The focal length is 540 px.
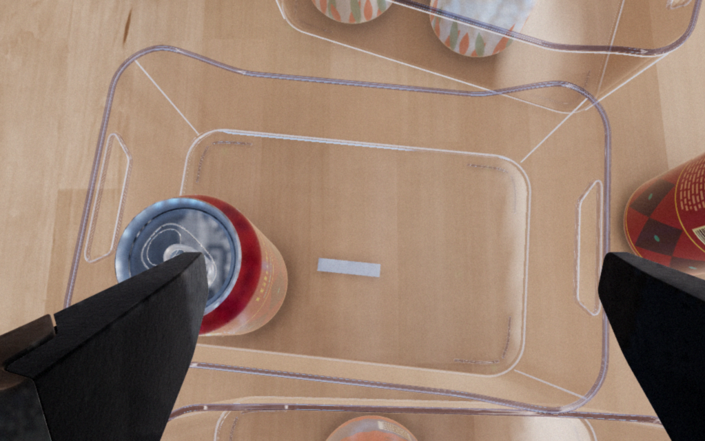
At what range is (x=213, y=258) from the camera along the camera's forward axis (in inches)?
9.25

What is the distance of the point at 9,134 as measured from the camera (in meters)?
0.379

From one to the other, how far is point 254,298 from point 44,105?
0.809 feet

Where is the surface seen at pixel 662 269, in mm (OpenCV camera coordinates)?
(54, 9, 95)

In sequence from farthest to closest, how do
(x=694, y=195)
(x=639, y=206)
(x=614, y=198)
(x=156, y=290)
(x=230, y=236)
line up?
1. (x=614, y=198)
2. (x=639, y=206)
3. (x=694, y=195)
4. (x=230, y=236)
5. (x=156, y=290)

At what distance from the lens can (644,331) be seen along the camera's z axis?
0.094 metres

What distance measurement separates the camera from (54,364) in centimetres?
6.2

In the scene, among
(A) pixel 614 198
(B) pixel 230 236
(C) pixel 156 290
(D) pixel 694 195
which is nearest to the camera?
(C) pixel 156 290

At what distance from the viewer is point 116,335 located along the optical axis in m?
0.074

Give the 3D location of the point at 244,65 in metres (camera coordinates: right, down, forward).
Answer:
(-0.077, -0.111, 0.387)

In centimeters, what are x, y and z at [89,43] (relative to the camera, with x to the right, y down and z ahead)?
(-19.1, -12.8, 39.2)

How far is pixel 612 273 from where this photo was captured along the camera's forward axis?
0.104m

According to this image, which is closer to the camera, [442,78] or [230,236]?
[230,236]

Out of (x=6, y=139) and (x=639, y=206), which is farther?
(x=6, y=139)

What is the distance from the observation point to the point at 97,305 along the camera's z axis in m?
0.079

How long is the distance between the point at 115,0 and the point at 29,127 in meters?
0.112

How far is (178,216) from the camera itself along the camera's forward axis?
0.784ft

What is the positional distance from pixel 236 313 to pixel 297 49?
0.221 meters

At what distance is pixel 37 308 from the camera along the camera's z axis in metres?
0.354

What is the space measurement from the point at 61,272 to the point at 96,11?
0.631 feet

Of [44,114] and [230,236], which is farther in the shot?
[44,114]

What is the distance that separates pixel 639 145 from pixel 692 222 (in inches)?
4.26

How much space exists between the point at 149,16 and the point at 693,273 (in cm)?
40.2
